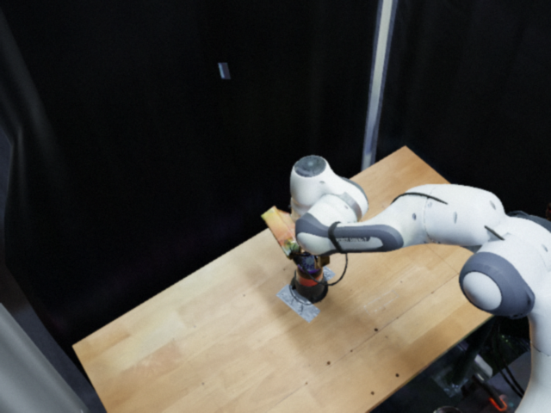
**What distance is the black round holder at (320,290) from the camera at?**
The black round holder at (320,290) sits about 166 cm away.

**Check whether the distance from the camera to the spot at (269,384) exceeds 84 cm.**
yes

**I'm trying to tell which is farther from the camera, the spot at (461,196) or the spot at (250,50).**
The spot at (250,50) is further away.

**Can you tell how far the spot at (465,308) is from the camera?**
164 cm or so.

